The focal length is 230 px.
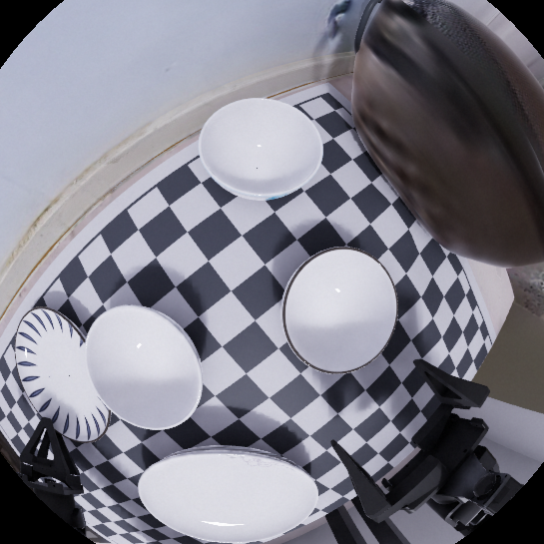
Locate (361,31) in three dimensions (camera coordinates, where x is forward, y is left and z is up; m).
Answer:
(0.118, -0.084, 0.223)

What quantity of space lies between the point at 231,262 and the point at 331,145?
0.20 m

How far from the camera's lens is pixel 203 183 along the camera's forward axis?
0.24m

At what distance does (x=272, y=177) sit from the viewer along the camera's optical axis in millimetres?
241

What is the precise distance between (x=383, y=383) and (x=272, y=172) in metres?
0.29

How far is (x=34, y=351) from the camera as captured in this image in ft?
0.60

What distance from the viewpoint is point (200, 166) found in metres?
0.24

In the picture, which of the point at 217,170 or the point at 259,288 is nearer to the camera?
the point at 217,170

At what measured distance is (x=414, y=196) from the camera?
224 millimetres

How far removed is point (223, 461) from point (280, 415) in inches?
3.43

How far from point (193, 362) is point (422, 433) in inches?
9.43

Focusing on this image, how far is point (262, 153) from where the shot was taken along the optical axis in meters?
0.24

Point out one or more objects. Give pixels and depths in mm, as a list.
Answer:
- brown rice cooker [470,134]: 110 mm
- white bowl [260,150]: 240 mm
- white plate [283,492]: 200 mm

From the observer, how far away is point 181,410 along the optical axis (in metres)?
0.18

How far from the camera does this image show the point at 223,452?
171mm

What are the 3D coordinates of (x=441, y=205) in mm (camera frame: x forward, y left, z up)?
(190, -178, 68)

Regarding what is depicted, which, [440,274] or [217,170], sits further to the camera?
[440,274]
